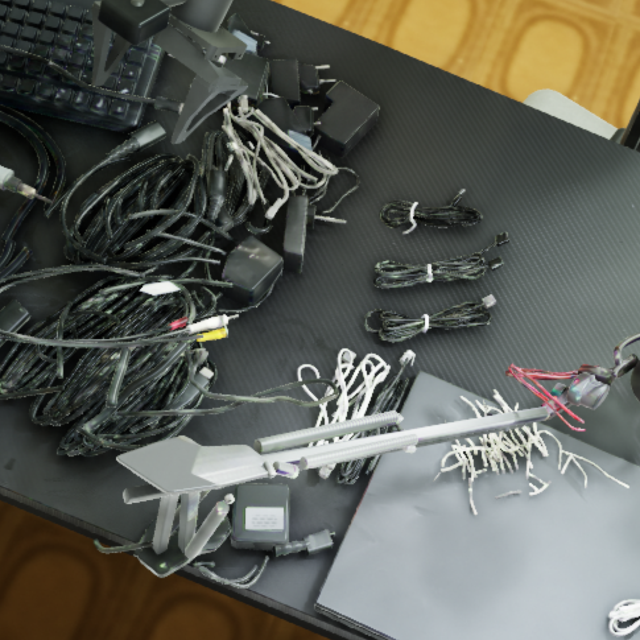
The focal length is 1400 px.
Looking at this photo, what's the depth of the spot at column 296, row 356? [feet] Round it. Spell it out.
four feet
Range to the spot at column 374, row 119? [feet] Round it. Spell it out.
five feet
Determine whether the black power adapter at column 268, row 515 is positioned at a distance of less than 2 feet from the camera. Write 1 for yes and 0 for no.
0
